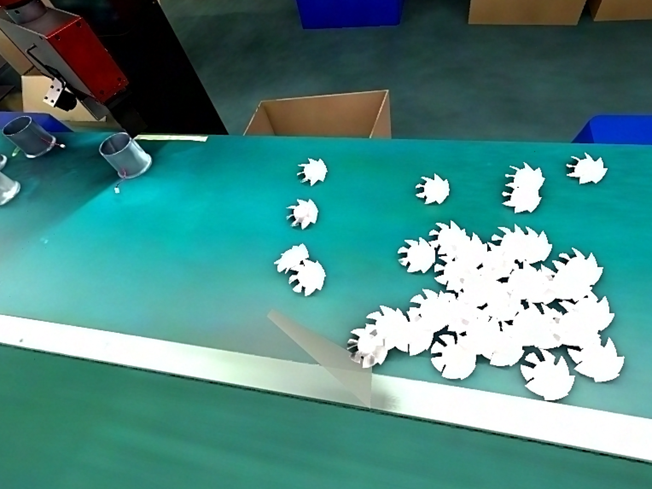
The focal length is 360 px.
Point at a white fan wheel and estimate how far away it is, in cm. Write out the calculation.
Position in the image: (536, 333)
Edges: (515, 340), (537, 308)
Apparent size = √((537 - 515)² + (340 - 308)²) = 39 px
True size ≈ 4.1 cm
Depth = focal length · true size / apparent size = 360 · 4.1 / 39 = 37.8 cm
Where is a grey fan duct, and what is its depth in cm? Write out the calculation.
Position in the image: (126, 148)
Edges: (106, 139), (135, 177)
Apparent size = √((135 - 106)² + (177 - 139)²) = 48 px
True size ≈ 7.5 cm
Depth = focal length · true size / apparent size = 360 · 7.5 / 48 = 56.2 cm
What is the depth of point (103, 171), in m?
0.63
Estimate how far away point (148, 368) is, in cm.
41.9
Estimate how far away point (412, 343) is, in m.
0.39
